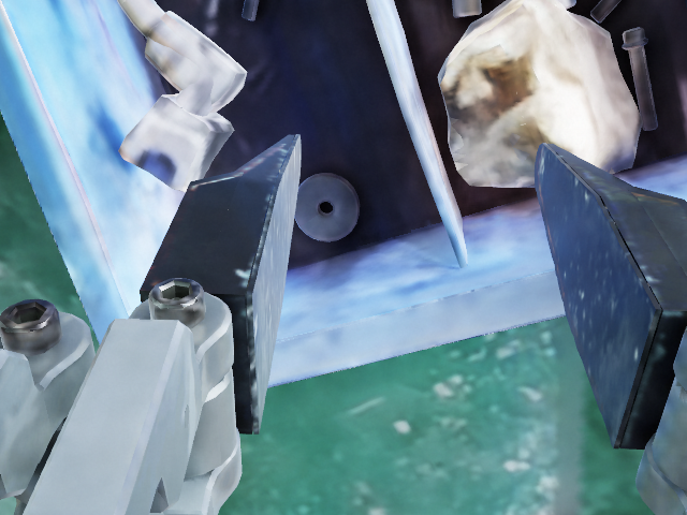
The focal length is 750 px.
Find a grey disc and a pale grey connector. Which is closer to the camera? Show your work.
Grey disc: at (342, 206), depth ≈ 30.8 cm
Pale grey connector: at (200, 133), depth ≈ 21.6 cm
Depths: 21.6 < 30.8
Answer: pale grey connector
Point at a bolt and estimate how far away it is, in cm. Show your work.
Pixel: (636, 42)
Opposite edges: (633, 28), (645, 130)
Apparent size = √((645 - 633)² + (130 - 28)²) = 103 px
True size ≈ 3.8 cm
Depth = focal length × true size / apparent size = 750 × 3.8 / 103 = 27.7 cm
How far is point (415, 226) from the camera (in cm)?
31.1
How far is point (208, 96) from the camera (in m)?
0.22
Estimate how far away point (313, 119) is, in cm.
30.5
